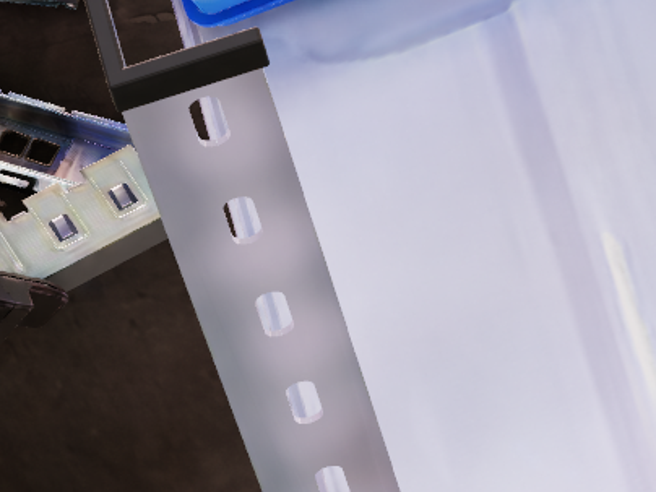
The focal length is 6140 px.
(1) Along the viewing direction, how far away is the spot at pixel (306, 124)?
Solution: Estimated at 1.88 m.
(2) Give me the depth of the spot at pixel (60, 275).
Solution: It's 2.05 m away.
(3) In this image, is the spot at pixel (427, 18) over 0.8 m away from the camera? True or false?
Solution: True.
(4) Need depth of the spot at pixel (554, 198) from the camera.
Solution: Looks like 1.84 m.
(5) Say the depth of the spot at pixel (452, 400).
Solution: 1.82 m from the camera.
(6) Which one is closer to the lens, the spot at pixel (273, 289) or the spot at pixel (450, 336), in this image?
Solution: The spot at pixel (273, 289) is nearer.
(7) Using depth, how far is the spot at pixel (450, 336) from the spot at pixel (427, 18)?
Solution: Best guess: 0.11 m.
